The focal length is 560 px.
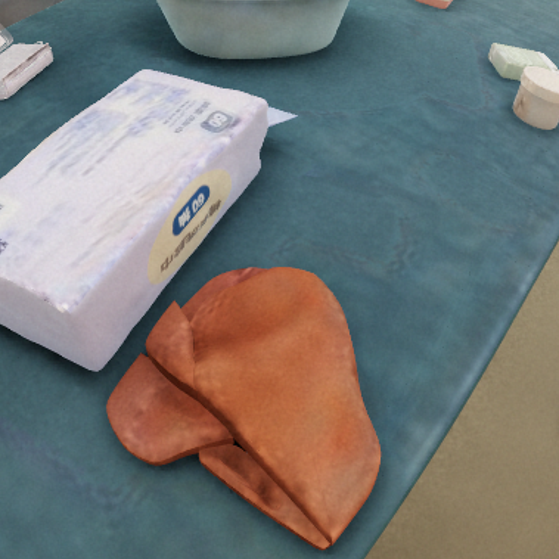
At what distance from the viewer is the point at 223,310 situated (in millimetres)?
311

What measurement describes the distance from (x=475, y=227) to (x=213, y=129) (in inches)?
7.98

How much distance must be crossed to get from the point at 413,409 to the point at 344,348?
2.13 inches

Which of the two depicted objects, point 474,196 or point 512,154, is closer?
point 474,196

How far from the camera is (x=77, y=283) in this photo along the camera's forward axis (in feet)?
0.83

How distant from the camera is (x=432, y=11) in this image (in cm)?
70.1

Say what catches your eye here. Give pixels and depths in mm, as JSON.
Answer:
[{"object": "light purple tissue pack", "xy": [152, 205], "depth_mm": 292}, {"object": "orange-brown cloth", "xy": [300, 429], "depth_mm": 261}, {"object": "white round jar", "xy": [524, 102], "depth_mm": 505}, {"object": "light blue basin", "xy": [276, 21], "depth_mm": 509}]

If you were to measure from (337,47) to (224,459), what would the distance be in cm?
48.2

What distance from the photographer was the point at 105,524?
24.7cm

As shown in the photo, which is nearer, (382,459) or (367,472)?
(367,472)

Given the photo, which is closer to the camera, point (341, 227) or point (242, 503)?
point (242, 503)

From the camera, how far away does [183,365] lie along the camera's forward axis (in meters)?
0.28

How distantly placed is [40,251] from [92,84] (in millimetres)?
319

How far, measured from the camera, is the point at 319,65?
554 mm

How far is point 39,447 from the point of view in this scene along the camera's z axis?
0.27 metres

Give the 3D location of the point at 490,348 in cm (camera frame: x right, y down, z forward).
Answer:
(13.2, 4.0, 33.1)

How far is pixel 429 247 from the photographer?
384 millimetres

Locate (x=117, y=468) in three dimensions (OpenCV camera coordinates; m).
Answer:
(-0.084, 0.095, 0.267)
